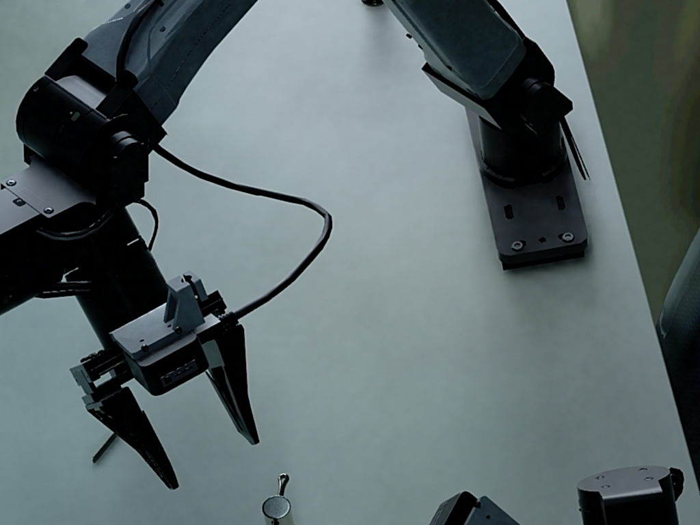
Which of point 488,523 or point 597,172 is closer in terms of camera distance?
point 488,523

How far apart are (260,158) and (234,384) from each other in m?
0.455

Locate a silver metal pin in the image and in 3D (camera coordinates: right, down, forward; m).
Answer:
(276, 512), at (-0.051, 0.173, 1.924)

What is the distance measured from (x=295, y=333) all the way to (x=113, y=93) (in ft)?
1.353

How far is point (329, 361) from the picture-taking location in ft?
6.872

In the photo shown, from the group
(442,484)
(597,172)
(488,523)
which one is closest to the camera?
(488,523)

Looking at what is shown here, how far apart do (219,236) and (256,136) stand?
0.366 ft

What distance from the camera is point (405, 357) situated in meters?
2.089

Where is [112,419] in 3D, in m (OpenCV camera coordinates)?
(-0.157, 0.104, 1.841)

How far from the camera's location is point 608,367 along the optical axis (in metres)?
2.060

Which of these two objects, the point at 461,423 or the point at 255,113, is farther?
the point at 255,113

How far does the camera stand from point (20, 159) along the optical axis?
7.470 feet

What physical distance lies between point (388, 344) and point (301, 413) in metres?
0.090

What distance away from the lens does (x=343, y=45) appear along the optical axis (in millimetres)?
2324

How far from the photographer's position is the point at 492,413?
204.4 cm

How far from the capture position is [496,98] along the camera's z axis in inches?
80.61

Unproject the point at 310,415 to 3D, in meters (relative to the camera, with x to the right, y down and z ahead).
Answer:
(-0.029, 0.113, 2.062)

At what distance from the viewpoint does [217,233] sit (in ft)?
7.206
